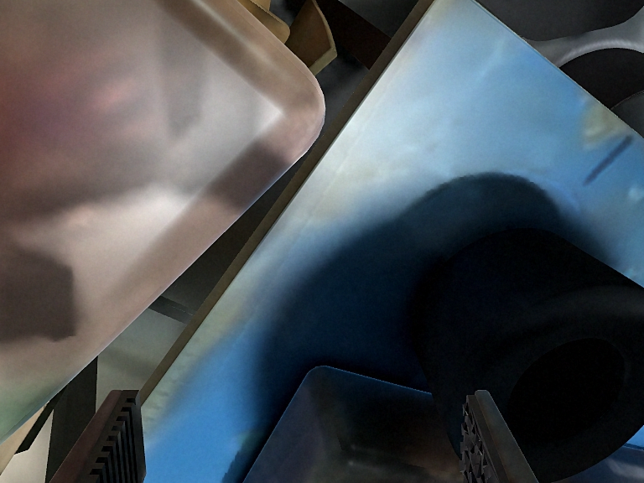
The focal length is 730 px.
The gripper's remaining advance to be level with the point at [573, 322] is 13.3 cm.
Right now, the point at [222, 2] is 11.2 cm from the gripper tips.
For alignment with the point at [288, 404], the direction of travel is left.
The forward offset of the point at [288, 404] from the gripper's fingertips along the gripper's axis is 19.5 cm.
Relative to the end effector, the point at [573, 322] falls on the right.
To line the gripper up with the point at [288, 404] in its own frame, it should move 1.3 cm to the left and 10.7 cm down.
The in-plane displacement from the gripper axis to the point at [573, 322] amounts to 11.5 cm to the right and 3.0 cm down.
